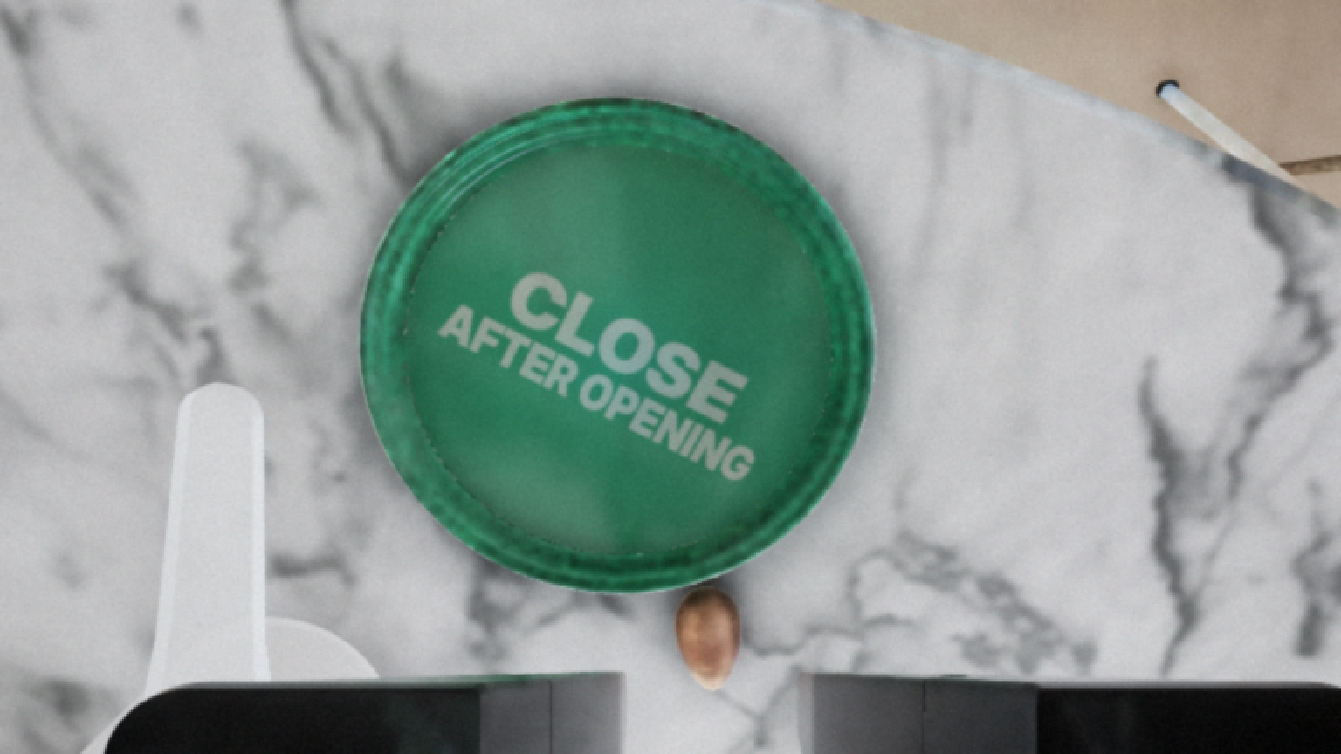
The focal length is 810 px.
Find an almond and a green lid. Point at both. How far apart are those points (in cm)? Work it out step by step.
Almond: pixel (702, 630), depth: about 15.0 cm
Green lid: pixel (688, 344), depth: about 13.7 cm
Gap across the image: about 5.3 cm
Depth gap = 15.0 - 13.7 = 1.3 cm
Total distance = sqrt(gap across the image^2 + depth gap^2) = sqrt(5.3^2 + 1.3^2) = 5.5 cm
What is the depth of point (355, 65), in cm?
13.0
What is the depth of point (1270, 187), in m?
0.133
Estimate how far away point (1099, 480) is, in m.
0.148
